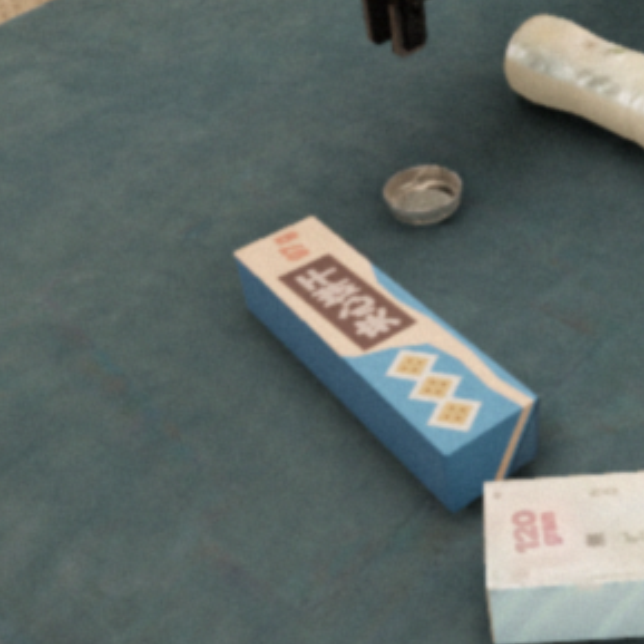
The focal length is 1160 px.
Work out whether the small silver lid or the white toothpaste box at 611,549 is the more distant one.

the small silver lid

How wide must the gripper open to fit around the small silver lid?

approx. 0.050 m

